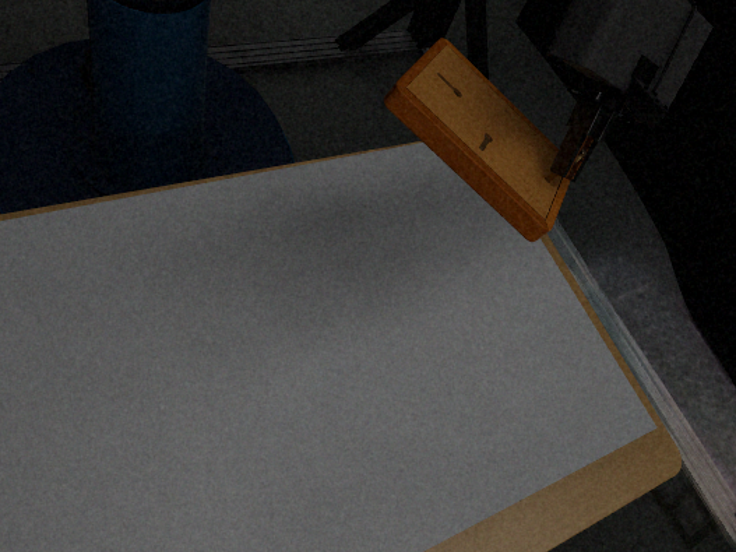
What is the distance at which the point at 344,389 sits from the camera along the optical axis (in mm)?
781

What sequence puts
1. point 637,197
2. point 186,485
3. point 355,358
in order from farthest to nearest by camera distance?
point 637,197 > point 355,358 > point 186,485

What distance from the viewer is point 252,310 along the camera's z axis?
0.800m

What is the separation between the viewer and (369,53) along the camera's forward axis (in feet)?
6.349

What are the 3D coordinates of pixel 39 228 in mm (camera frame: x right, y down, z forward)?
(-363, -52, 783)

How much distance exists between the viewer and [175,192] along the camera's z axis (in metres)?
0.854

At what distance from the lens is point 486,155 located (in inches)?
21.84

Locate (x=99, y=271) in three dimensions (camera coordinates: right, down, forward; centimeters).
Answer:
(-29.5, -0.4, 77.5)

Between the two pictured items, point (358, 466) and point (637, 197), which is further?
point (637, 197)

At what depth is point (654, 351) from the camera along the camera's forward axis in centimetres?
170.0

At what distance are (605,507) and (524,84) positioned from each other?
156.4 centimetres

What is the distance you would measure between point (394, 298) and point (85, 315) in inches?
13.89

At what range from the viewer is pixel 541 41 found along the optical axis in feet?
7.136

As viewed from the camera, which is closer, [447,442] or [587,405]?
[447,442]

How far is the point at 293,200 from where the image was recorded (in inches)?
35.28

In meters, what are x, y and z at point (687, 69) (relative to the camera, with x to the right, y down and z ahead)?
(0.273, -0.176, 0.569)

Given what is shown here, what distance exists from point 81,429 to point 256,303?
0.741 feet

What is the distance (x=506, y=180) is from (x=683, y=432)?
4.253 feet

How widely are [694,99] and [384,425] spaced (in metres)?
1.433

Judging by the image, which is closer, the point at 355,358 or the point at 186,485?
the point at 186,485

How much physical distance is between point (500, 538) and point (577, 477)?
135 mm

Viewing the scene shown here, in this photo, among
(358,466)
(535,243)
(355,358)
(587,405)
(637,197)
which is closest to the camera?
(358,466)

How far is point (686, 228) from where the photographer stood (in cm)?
182.6
